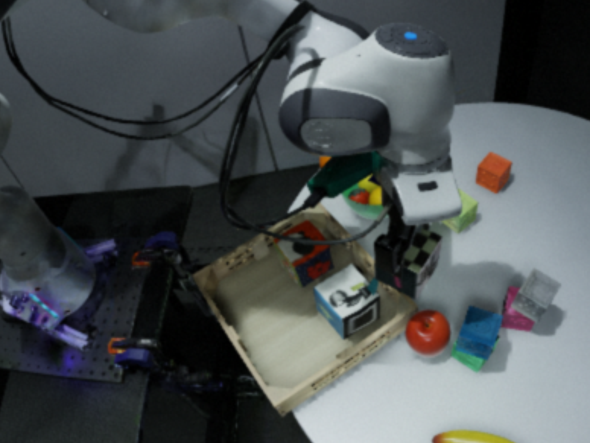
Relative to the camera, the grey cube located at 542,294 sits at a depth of 0.666 metres.
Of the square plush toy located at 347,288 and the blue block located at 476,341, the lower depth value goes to the blue block.
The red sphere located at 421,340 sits 0.702 metres from the camera.
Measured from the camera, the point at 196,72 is 1.712 metres away.
